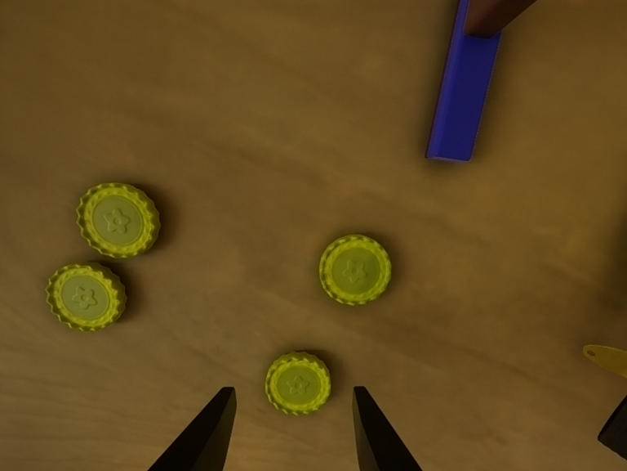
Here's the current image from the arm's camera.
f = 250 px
Check whether the distance from the camera to the yellow disc at 292,386 exceeds 2 inches. Return a boolean. -> True
How far does point 493,430 lie from the point of view of this shot? -> 5.3 inches.
In terms of distance to the camera, which is greater: point 97,177 or point 465,411? -> Point 465,411.
From this vantage point, how far off is the blue board at 464,77? -> 3.6 inches.
